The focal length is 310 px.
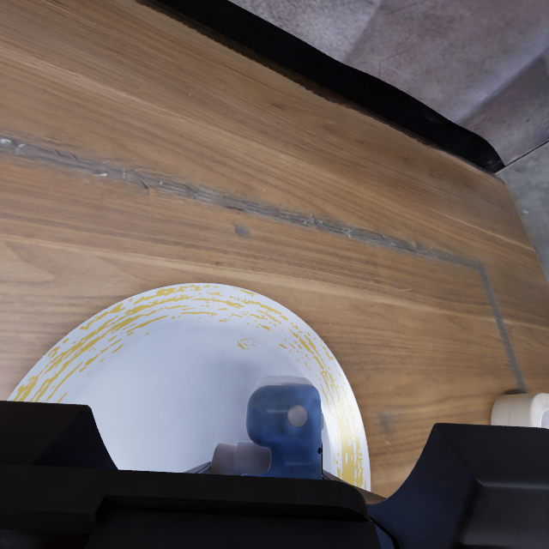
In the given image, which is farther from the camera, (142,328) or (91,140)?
(91,140)

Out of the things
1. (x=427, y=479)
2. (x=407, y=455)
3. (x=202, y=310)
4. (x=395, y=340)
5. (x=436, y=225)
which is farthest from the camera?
(x=436, y=225)

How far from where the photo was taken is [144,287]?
24.7 cm

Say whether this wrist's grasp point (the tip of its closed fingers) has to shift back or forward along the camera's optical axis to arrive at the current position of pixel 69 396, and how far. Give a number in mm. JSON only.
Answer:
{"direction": "forward", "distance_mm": 54}

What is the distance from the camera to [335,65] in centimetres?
48.2

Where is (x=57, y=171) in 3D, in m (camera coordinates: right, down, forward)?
(-0.172, -0.082, 0.249)

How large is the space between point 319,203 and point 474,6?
0.281m

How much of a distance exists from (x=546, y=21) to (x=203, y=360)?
21.29 inches

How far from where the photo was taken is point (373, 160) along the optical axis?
48.0 centimetres

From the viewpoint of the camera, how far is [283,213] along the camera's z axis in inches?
13.71

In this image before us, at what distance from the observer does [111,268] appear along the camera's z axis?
240 millimetres

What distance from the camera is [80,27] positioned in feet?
1.027

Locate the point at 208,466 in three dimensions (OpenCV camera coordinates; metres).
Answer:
(-0.027, 0.079, 0.129)

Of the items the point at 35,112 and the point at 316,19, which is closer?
the point at 35,112

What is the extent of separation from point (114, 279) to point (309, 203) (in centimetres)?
22.9

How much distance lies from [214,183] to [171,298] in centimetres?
13.7

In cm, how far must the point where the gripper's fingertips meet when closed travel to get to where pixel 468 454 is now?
12.3

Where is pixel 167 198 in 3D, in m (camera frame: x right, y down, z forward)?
(-0.097, -0.069, 0.287)

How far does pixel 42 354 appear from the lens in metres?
0.201

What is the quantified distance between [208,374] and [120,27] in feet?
1.226

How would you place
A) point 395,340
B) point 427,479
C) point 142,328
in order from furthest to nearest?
1. point 395,340
2. point 142,328
3. point 427,479

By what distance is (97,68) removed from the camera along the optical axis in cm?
30.4

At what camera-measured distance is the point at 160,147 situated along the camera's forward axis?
30.4 cm

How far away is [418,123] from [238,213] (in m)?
0.470

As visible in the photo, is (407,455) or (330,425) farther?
(407,455)

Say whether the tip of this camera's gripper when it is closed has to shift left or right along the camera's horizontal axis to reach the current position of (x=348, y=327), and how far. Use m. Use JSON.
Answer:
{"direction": "right", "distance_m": 0.084}

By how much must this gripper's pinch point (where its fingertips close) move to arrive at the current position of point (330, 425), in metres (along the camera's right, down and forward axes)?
(0.054, 0.042, 0.131)
